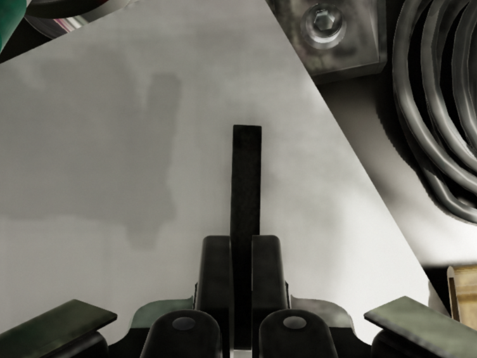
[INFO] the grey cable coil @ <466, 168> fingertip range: 4.5 inches.
